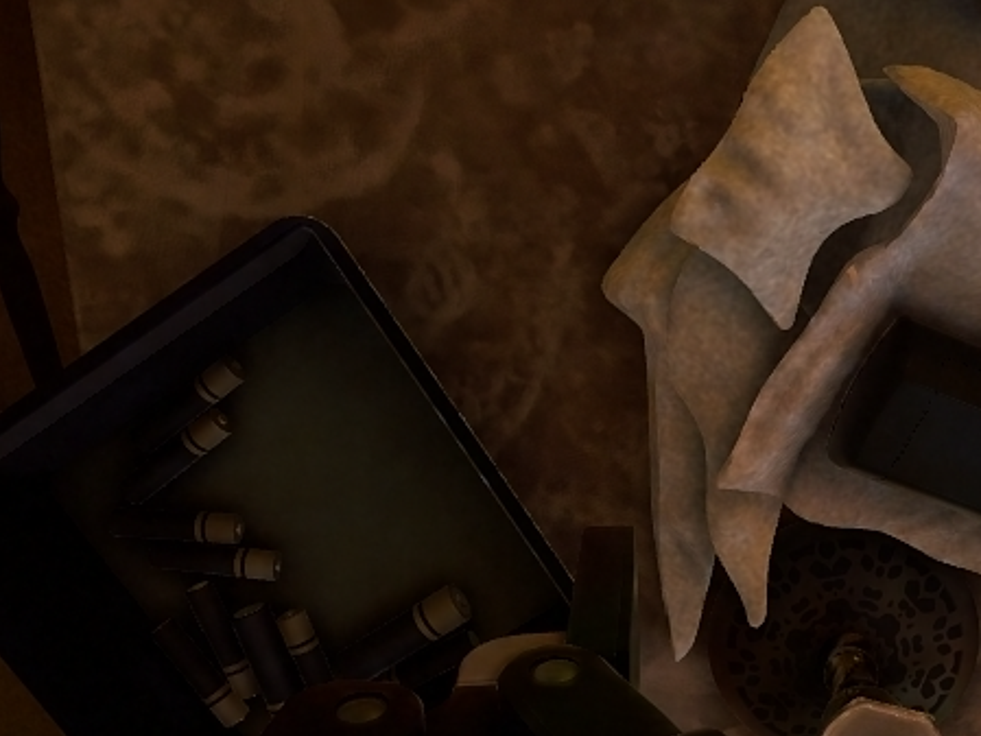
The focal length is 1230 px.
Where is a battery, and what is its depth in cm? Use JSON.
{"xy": [365, 651], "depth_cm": 42.5}
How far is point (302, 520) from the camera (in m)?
0.42
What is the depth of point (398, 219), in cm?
39.6
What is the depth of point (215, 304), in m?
0.37
